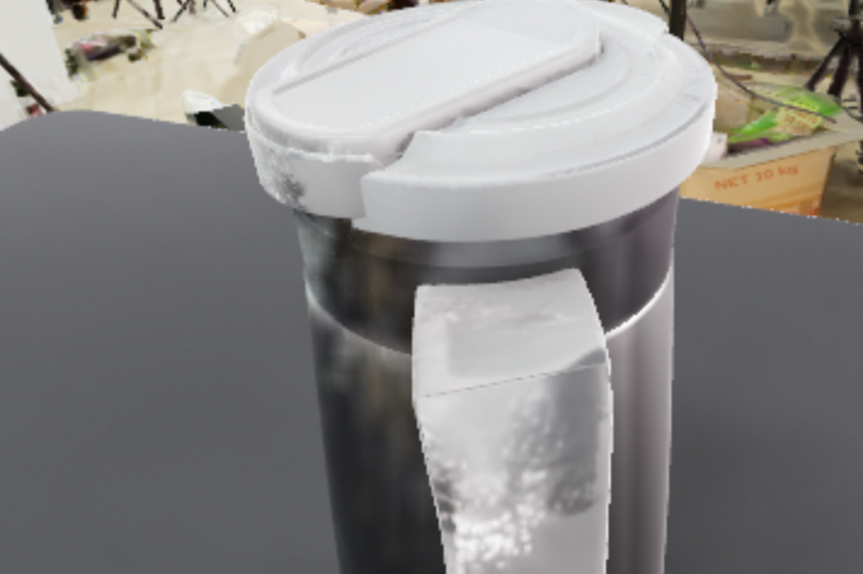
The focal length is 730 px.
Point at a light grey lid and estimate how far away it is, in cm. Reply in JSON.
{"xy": [488, 156], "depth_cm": 10.7}
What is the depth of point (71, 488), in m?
0.330
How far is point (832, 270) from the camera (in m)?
0.470
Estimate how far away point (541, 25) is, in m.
0.141
